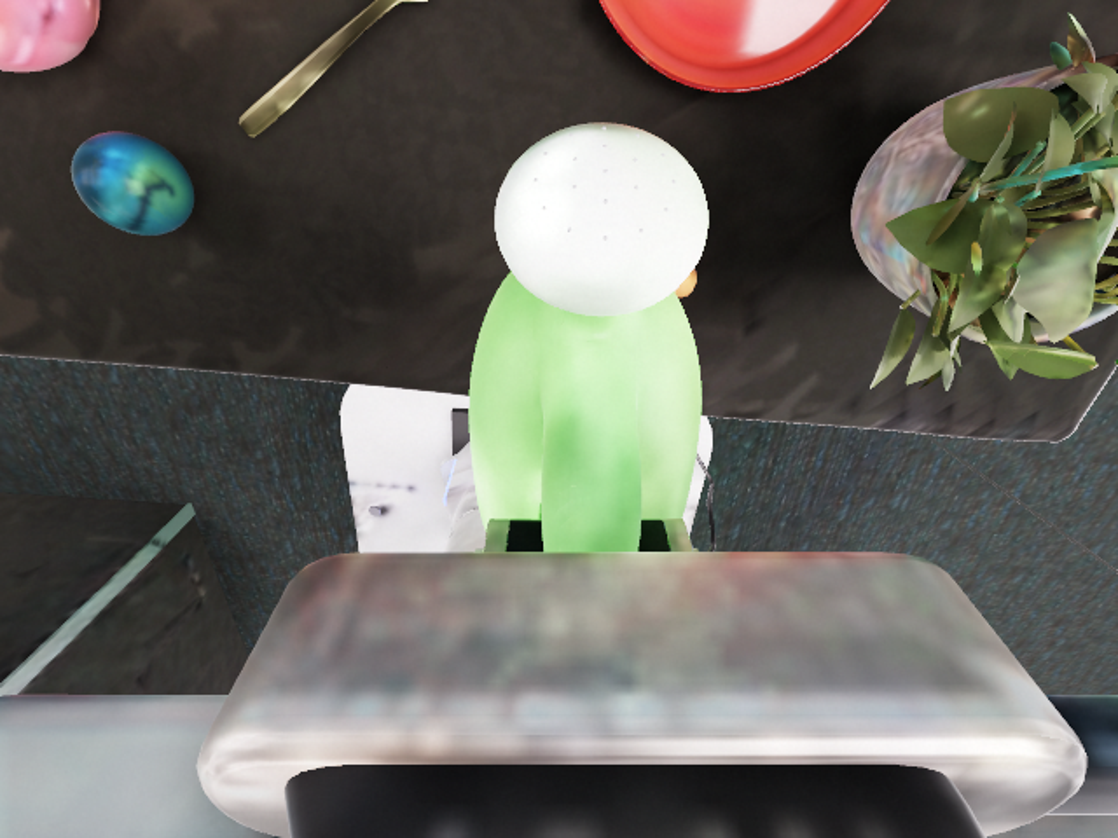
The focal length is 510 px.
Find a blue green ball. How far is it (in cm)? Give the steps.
Position in the image: (119, 196)
Edges: (111, 225), (154, 141)
Apparent size = sqrt((154 - 111)^2 + (225 - 141)^2) = 94 px
True size: about 6.1 cm
Depth = focal length * true size / apparent size = 510 * 6.1 / 94 = 33.1 cm
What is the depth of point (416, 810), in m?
0.043
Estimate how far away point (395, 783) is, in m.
0.045
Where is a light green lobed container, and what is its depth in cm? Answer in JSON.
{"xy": [626, 360], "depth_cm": 11.3}
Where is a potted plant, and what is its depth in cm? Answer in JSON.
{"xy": [1000, 201], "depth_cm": 21.1}
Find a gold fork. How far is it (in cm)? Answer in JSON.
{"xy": [285, 96], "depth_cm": 33.6}
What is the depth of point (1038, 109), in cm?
19.2
